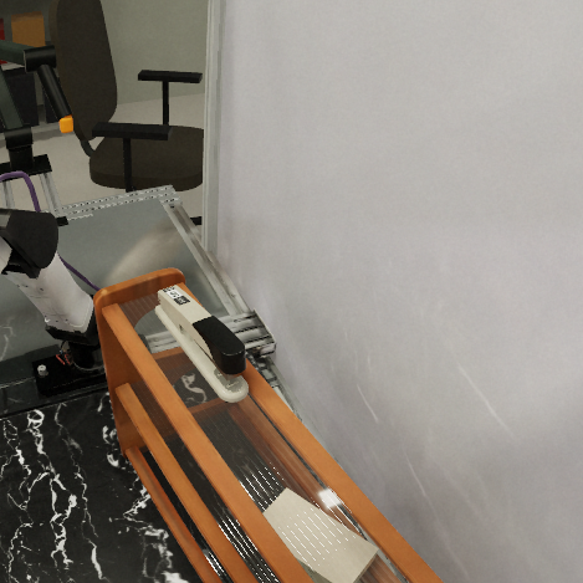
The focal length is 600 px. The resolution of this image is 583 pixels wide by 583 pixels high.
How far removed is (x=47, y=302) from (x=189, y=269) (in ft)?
1.587

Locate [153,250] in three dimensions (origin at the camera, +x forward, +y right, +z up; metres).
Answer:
(1.237, -0.291, 0.088)

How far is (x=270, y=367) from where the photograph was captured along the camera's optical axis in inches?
41.56

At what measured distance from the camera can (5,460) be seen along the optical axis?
79.4 cm

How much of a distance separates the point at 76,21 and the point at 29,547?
5.876 ft

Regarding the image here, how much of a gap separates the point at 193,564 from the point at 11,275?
0.422 m

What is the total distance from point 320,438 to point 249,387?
40.1 centimetres

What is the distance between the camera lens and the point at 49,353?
0.974 m

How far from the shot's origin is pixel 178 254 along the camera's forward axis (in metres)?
1.235

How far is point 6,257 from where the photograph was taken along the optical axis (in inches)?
22.49

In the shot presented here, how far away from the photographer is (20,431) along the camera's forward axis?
2.752ft

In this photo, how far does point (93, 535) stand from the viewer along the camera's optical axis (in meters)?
0.725

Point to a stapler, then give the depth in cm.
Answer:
(210, 354), 56.1 cm

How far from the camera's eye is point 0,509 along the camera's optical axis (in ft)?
2.395

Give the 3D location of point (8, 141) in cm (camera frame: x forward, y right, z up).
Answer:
(138.0, -72.0, 39.4)
